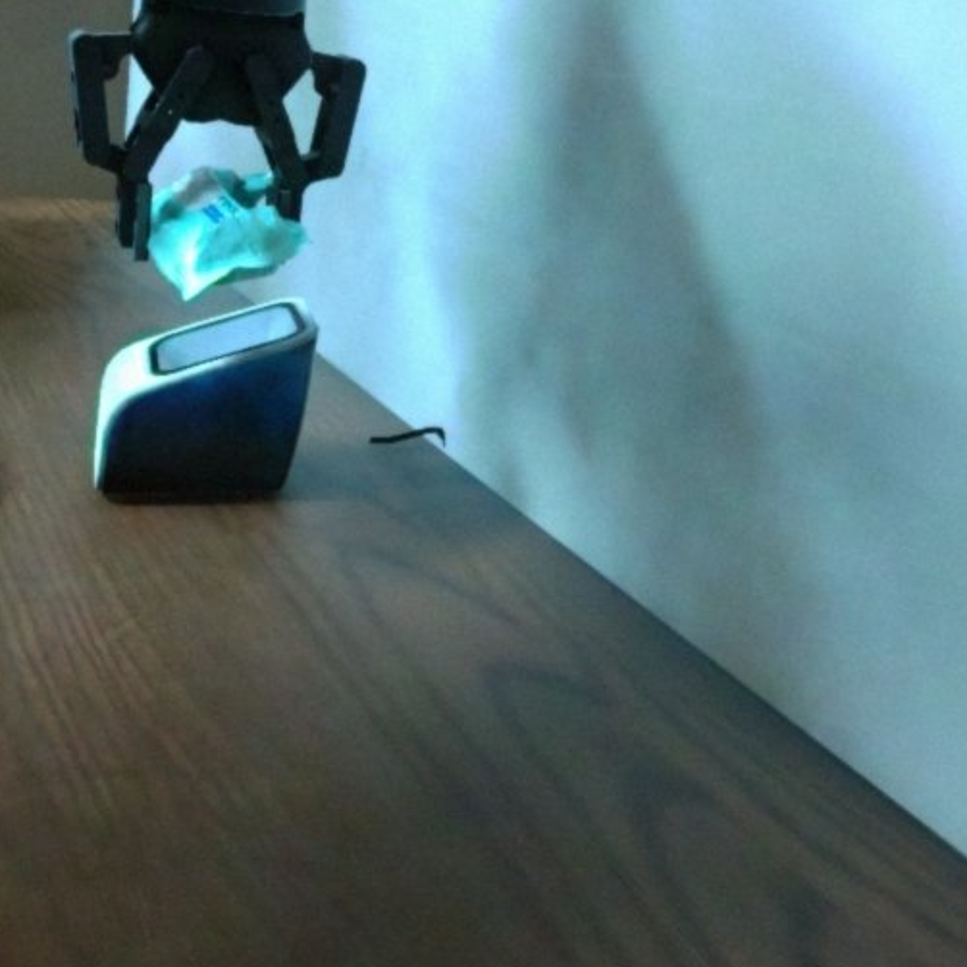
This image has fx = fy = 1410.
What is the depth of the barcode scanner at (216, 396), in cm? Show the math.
Real size ≈ 10.7 cm
Endpoints: (100, 396), (308, 396)
Apparent size = 308 − 100 = 208 px
Depth = focal length × real size / apparent size = 1410 × 10.7 / 208 = 72.5 cm
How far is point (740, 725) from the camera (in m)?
0.568
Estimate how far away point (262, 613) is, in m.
0.614
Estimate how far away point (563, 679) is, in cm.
58.9
